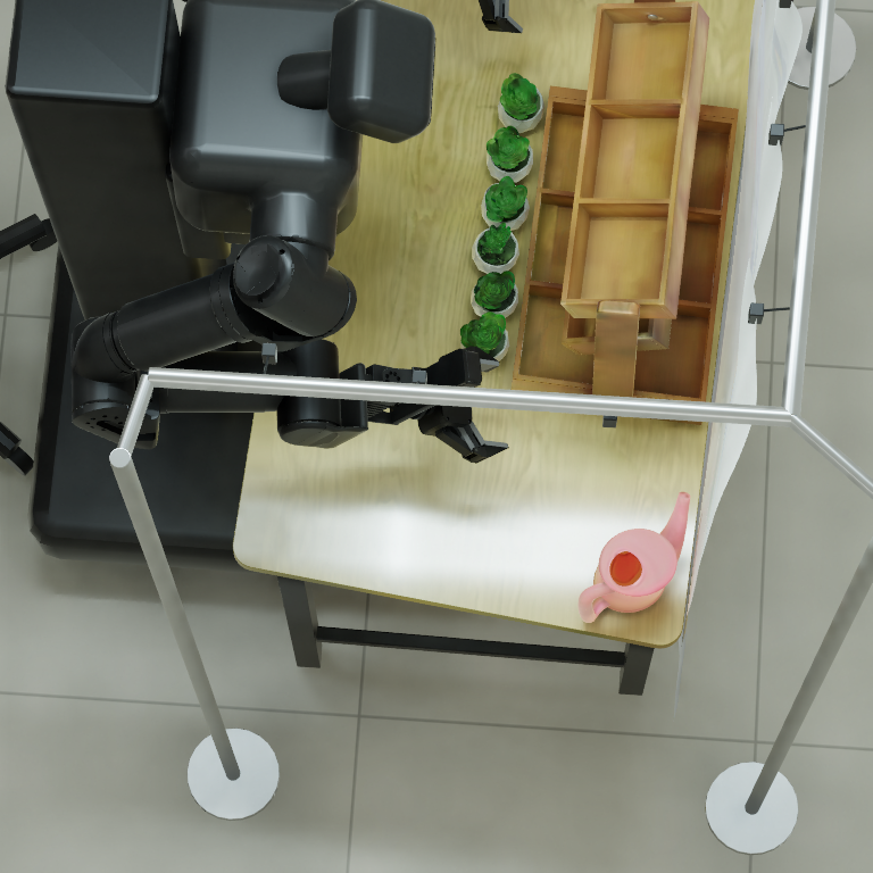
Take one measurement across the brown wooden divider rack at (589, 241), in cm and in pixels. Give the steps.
True span ~ 25.8 cm
Edges: (536, 187), (727, 209)
Span in pixels = sqrt((727 - 536)**2 + (209 - 187)**2) = 192 px
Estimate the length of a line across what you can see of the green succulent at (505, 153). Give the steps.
True span ~ 6.1 cm
Edges: (487, 153), (533, 153)
Span in pixels = 533 - 487 = 46 px
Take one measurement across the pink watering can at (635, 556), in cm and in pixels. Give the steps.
True span ~ 9.5 cm
Edges: (607, 543), (674, 575)
Span in pixels = sqrt((674 - 607)**2 + (575 - 543)**2) = 74 px
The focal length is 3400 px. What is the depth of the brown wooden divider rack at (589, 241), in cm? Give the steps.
Distance from the camera = focal length * true span / span in pixels = 3400 * 25.8 / 192 = 456.9 cm
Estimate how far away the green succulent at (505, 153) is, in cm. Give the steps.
Distance from the camera = focal length * true span / span in pixels = 3400 * 6.1 / 46 = 450.9 cm
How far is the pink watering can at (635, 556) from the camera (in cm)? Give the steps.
Distance from the camera = focal length * true span / span in pixels = 3400 * 9.5 / 74 = 436.5 cm
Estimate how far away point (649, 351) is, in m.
4.528
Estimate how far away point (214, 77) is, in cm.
394.0
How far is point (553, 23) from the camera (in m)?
4.664
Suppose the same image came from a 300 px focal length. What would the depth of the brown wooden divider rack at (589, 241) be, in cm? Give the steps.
Distance from the camera = focal length * true span / span in pixels = 300 * 25.8 / 192 = 40.3 cm
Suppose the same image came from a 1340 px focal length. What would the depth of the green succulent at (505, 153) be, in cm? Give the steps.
Distance from the camera = focal length * true span / span in pixels = 1340 * 6.1 / 46 = 177.7 cm
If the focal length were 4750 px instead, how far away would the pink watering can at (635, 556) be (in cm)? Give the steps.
Distance from the camera = focal length * true span / span in pixels = 4750 * 9.5 / 74 = 609.8 cm
